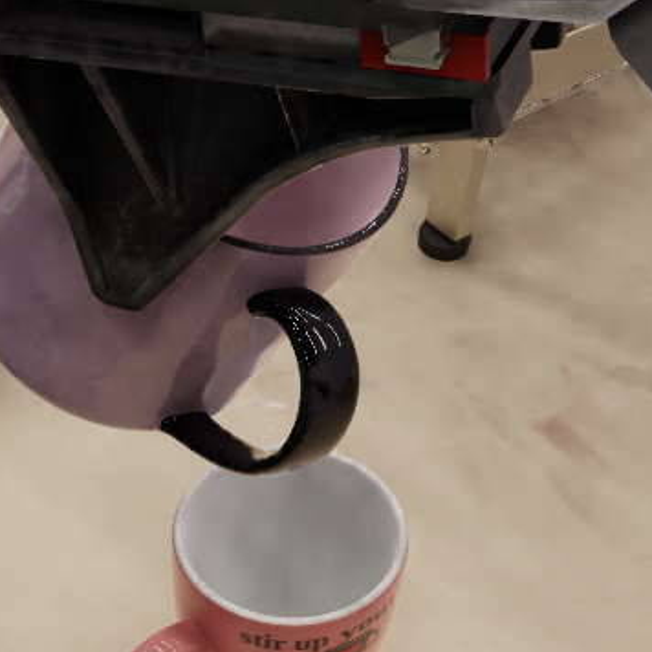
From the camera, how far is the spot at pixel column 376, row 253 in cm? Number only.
70.4
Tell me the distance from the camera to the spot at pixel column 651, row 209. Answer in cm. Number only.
74.3
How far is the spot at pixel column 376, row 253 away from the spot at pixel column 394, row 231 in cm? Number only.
1.8
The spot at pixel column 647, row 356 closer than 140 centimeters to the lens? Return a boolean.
True
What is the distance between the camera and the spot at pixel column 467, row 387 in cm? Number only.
64.6
